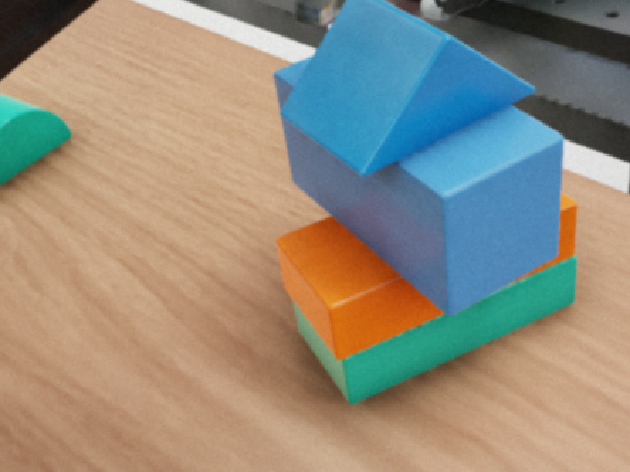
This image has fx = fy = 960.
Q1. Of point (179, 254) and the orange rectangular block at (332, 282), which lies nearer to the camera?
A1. I'd say the orange rectangular block at (332, 282).

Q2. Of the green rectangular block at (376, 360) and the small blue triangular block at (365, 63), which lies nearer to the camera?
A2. I'd say the small blue triangular block.

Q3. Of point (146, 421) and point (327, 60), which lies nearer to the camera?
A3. I'd say point (327, 60).

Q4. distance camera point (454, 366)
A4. The depth is 21.4 cm.

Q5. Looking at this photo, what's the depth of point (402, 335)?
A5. Point (402, 335) sits about 20.3 cm away.

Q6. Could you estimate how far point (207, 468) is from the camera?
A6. Roughly 20.1 cm.

